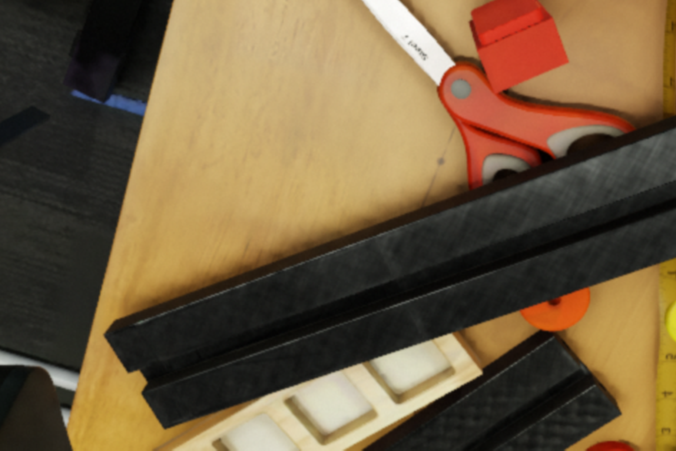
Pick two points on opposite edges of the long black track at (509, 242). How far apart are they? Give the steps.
Actual size: about 6.6 cm
Edges: (488, 183), (533, 306)
Size in pixels = sqrt((533 - 488)^2 + (306 - 183)^2) = 131 px
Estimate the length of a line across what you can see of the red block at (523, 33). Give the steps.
Actual size: about 3.1 cm
Edges: (478, 53), (554, 21)
Size in pixels = sqrt((554 - 478)^2 + (53 - 21)^2) = 82 px
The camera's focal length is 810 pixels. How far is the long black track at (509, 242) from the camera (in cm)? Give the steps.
Distance from the camera = focal length * actual size / size in pixels = 810 * 6.6 / 131 = 40.8 cm
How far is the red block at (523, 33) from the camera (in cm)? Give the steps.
Distance from the camera = focal length * actual size / size in pixels = 810 * 3.1 / 82 = 30.6 cm
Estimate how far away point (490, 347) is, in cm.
44.1
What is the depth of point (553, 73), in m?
0.38
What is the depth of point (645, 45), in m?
0.38
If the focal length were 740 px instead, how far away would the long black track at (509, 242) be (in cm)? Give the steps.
Distance from the camera = focal length * actual size / size in pixels = 740 * 6.6 / 131 = 37.3 cm
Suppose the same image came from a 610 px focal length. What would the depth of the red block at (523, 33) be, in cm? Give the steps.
Distance from the camera = focal length * actual size / size in pixels = 610 * 3.1 / 82 = 23.1 cm
